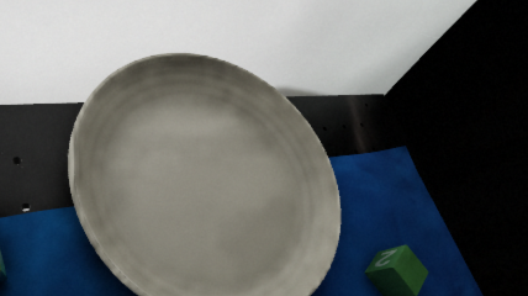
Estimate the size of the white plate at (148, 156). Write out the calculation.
Actual size ≈ 19.8 cm
Edge pixels: (98, 84), (310, 295)
Size in the image = √((310 - 98)² + (295 - 84)²) = 299 px
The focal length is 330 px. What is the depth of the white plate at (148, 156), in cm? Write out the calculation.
Distance = focal length · actual size / size in the image = 330 · 19.8 / 299 = 21.9 cm
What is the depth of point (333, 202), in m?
0.266
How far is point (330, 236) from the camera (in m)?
0.253
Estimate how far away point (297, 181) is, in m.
0.284
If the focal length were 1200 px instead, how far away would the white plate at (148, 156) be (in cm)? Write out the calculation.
Distance = focal length · actual size / size in the image = 1200 · 19.8 / 299 = 79.5 cm
